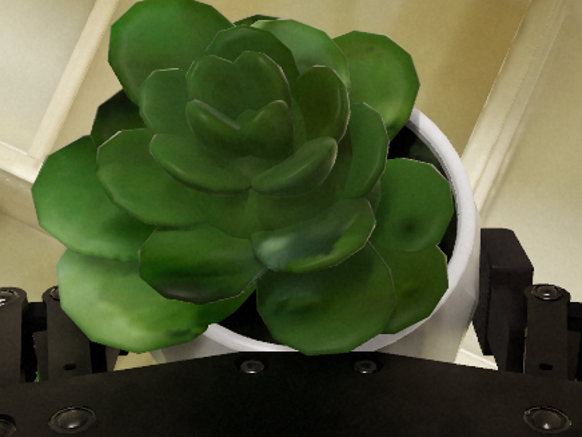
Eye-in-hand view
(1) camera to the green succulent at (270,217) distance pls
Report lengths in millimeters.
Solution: 138mm.
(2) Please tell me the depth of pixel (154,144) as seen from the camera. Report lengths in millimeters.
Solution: 131mm.
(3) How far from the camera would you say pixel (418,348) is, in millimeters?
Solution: 156mm.
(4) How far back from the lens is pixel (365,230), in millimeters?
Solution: 134mm.
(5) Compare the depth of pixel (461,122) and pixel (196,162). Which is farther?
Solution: Pixel (461,122).
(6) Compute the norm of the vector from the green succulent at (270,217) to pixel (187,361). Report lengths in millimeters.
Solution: 23mm.
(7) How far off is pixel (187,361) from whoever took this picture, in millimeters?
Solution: 137mm.
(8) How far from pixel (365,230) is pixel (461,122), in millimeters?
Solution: 205mm.
